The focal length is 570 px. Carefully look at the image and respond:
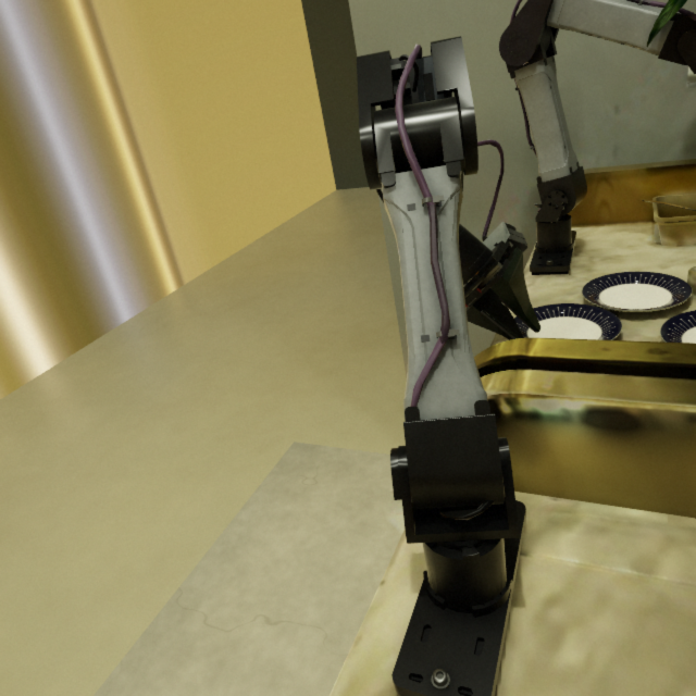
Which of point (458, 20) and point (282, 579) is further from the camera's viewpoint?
point (282, 579)

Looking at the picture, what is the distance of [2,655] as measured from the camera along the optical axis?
1.454m

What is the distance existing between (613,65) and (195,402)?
1.928m

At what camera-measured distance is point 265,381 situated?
2500 millimetres

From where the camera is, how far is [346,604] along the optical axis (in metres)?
1.406

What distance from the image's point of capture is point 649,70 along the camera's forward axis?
1115mm

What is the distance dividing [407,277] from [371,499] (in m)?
1.376

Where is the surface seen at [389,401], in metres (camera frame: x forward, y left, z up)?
(2.177, -0.159, -0.204)

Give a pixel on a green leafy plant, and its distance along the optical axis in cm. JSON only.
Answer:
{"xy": [666, 16], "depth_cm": 79.1}

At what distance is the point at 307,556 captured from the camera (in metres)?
1.565

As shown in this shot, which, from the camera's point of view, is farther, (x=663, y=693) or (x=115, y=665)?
(x=115, y=665)

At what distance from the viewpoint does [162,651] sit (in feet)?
4.522

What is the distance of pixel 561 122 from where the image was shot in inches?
38.74

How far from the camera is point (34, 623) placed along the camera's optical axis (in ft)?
5.010

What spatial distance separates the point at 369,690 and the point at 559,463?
0.855 feet

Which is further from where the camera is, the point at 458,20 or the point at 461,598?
the point at 458,20

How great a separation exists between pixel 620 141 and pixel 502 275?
2.397 feet

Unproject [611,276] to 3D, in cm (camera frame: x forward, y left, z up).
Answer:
(94.6, -43.5, 11.8)
